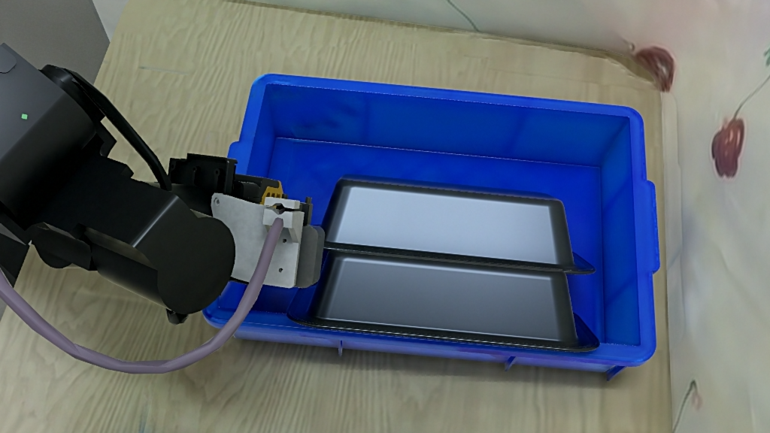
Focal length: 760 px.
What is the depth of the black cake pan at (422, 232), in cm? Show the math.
True span ~ 20.3 cm
Edge pixels: (325, 210), (569, 234)
Span in pixels = sqrt((569 - 325)**2 + (234 - 210)**2) = 245 px
Distance from the camera = focal length * true span / span in pixels = 760 * 20.3 / 245 = 63.0 cm
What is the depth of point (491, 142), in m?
0.765
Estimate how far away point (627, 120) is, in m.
0.717
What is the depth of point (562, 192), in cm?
77.1
